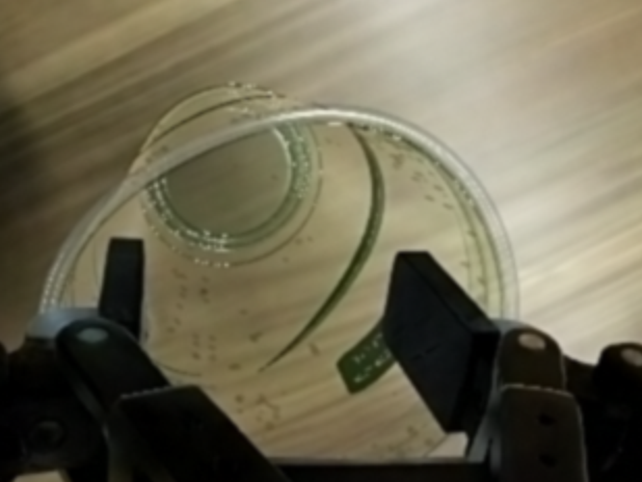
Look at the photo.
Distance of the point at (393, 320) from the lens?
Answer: Looks like 172 millimeters.
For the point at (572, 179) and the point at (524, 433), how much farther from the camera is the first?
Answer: Roughly 229 millimeters farther from the camera.
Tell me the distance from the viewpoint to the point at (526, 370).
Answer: About 125 millimeters from the camera.
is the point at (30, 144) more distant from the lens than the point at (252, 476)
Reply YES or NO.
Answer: YES
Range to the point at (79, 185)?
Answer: 304 millimeters.
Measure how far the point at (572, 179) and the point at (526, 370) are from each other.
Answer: 223 millimeters
